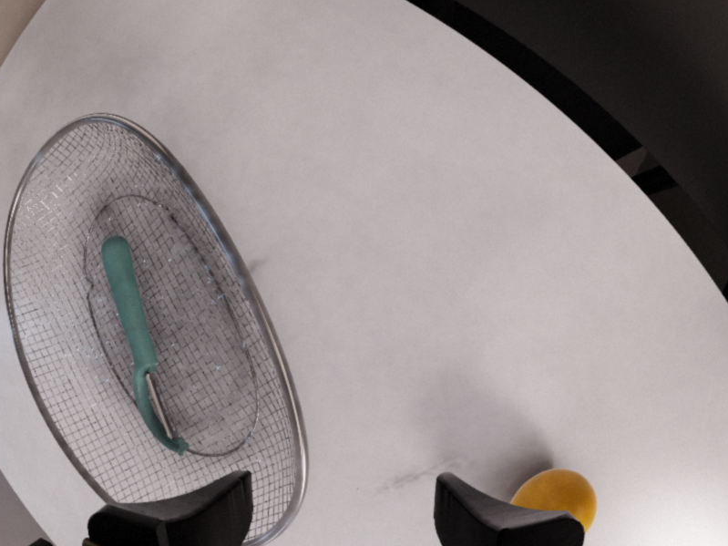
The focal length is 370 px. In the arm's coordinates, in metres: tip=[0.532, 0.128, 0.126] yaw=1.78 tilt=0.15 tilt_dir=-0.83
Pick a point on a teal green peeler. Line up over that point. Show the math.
Teal green peeler: pixel (115, 249)
Spot straight below the gripper: (369, 408)
Gap right in the image: about -0.175 m
Gap up in the image: about 0.102 m
Image right, in the arm's axes = (cos(yaw), sin(yaw)) = (cos(1.78), sin(1.78)) = (-0.208, 0.978)
Image up, in the arm's axes = (-sin(yaw), cos(yaw)) = (-0.978, -0.208)
Move = gap right * image right + gap up * image up = -0.175 * (-0.208, 0.978) + 0.102 * (-0.978, -0.208) = (-0.063, -0.192) m
Goal = tip + move = (0.532, 0.128) + (-0.063, -0.192) = (0.469, -0.064) m
Length of the move = sqrt((-0.063)^2 + (-0.192)^2) = 0.202 m
Lined up already (within 0.02 m)? 0.202 >= 0.02, so no
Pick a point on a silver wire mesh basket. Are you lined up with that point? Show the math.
Silver wire mesh basket: pixel (274, 355)
Spot straight below the gripper: (369, 408)
Gap right in the image: about -0.037 m
Gap up in the image: about 0.051 m
Image right, in the arm's axes = (cos(yaw), sin(yaw)) = (cos(1.78), sin(1.78)) = (-0.208, 0.978)
Image up, in the arm's axes = (-sin(yaw), cos(yaw)) = (-0.978, -0.208)
Move = gap right * image right + gap up * image up = -0.037 * (-0.208, 0.978) + 0.051 * (-0.978, -0.208) = (-0.042, -0.047) m
Goal = tip + move = (0.532, 0.128) + (-0.042, -0.047) = (0.490, 0.081) m
Length of the move = sqrt((-0.042)^2 + (-0.047)^2) = 0.063 m
Lined up (within 0.02 m)? 0.063 >= 0.02, so no
